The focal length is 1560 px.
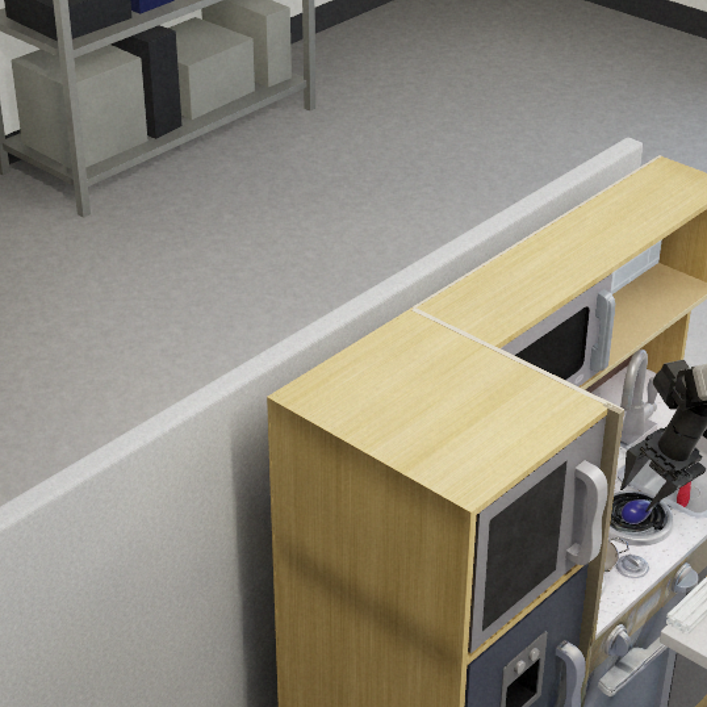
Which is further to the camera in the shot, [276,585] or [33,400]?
[33,400]

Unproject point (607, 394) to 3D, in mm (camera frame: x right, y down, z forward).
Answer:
(487, 79, 2992)

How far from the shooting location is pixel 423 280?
8.404ft

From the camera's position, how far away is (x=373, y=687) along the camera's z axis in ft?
7.739

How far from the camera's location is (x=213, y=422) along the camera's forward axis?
2.288 meters

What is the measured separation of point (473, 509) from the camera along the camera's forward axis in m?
2.023

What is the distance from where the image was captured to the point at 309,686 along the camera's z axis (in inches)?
97.99

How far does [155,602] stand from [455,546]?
1.746 feet

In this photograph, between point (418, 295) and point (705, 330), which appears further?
point (705, 330)

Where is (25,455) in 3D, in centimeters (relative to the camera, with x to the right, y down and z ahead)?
(-80.0, 24.8, 380.6)

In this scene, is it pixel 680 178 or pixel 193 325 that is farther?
pixel 193 325

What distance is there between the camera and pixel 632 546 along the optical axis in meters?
2.637

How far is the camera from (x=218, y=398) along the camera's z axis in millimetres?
2277

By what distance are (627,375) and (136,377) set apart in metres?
1.708

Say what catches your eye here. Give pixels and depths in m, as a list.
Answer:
- freezer door [513, 547]: 2.151 m
- blue-gray fridge door [505, 680]: 2.300 m

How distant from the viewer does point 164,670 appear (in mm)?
2443

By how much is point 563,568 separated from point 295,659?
472 millimetres

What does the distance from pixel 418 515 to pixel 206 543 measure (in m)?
0.437
